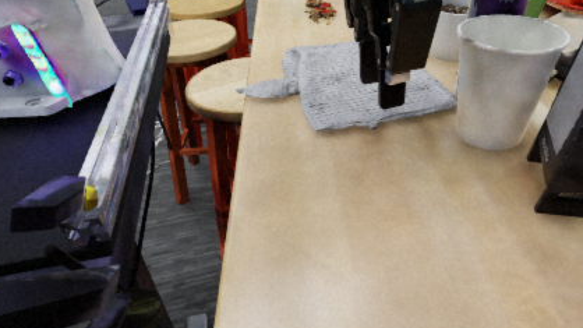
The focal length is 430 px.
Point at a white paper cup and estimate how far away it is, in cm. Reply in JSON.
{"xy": [500, 50], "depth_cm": 29.1}
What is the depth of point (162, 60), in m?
0.67
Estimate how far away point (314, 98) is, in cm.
41.7
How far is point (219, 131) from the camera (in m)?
1.14
